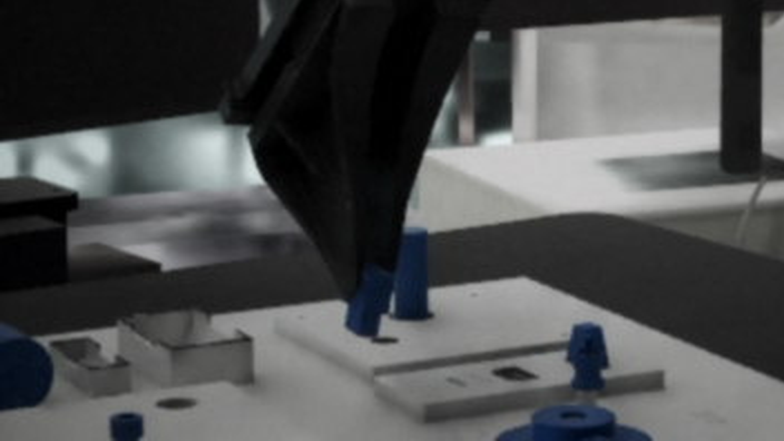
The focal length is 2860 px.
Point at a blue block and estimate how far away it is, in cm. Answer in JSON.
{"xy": [370, 306], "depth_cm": 114.3}
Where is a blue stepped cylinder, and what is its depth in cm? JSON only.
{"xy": [584, 370], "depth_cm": 119.0}
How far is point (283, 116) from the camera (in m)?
1.17
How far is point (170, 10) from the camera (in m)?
2.29
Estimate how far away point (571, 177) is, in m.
2.81
